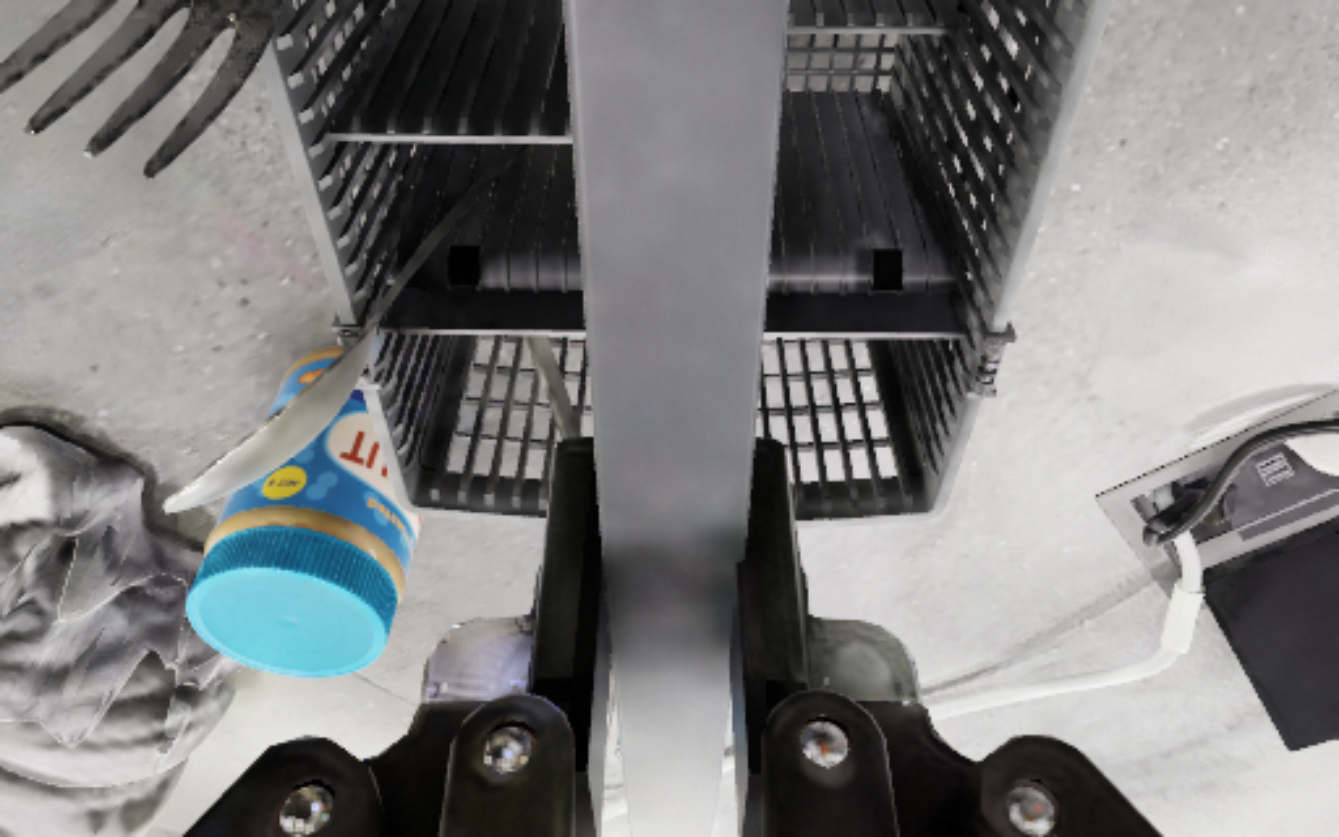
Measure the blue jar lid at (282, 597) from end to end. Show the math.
True size: about 7.0 cm
Endpoints: (199, 570), (389, 633)
Apparent size = sqrt((389 - 199)^2 + (633 - 570)^2) = 200 px
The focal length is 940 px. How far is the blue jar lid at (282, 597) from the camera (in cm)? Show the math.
Distance from the camera = focal length * true size / apparent size = 940 * 7.0 / 200 = 32.9 cm
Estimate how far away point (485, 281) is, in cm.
23.2
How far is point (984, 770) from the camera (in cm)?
8.7
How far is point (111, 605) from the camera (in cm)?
51.9
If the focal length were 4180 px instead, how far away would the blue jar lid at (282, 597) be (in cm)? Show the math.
Distance from the camera = focal length * true size / apparent size = 4180 * 7.0 / 200 = 146.3 cm
